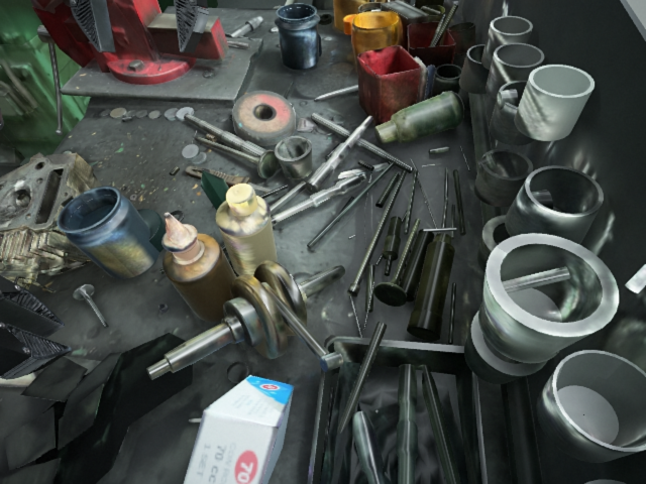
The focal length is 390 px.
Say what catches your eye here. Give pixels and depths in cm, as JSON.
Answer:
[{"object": "grinding wheel", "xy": [258, 117], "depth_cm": 63.0}, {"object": "dark blue container", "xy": [298, 26], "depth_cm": 65.4}, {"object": "dark punch", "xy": [323, 233], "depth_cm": 49.0}, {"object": "brown bottle", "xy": [213, 277], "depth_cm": 36.9}]

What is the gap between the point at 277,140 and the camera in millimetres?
600

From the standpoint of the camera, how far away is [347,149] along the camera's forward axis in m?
0.562

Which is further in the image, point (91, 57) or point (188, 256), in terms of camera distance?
point (91, 57)

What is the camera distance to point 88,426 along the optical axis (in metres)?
0.334

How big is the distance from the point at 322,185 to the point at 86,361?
345 mm

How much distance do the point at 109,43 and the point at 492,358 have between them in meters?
0.505

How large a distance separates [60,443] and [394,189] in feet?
1.485

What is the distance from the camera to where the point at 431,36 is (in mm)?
672

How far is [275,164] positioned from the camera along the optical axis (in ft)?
1.832

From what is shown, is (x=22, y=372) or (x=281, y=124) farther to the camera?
(x=281, y=124)

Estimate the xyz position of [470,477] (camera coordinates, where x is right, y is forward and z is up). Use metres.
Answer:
(0.115, 0.302, -0.183)

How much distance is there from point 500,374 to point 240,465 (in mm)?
191

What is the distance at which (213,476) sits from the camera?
225 millimetres

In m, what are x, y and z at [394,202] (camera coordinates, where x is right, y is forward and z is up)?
(0.095, 0.519, 0.053)

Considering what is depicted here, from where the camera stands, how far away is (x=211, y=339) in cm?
35.0

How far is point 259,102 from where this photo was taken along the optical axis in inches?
24.32

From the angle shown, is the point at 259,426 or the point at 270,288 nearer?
the point at 259,426
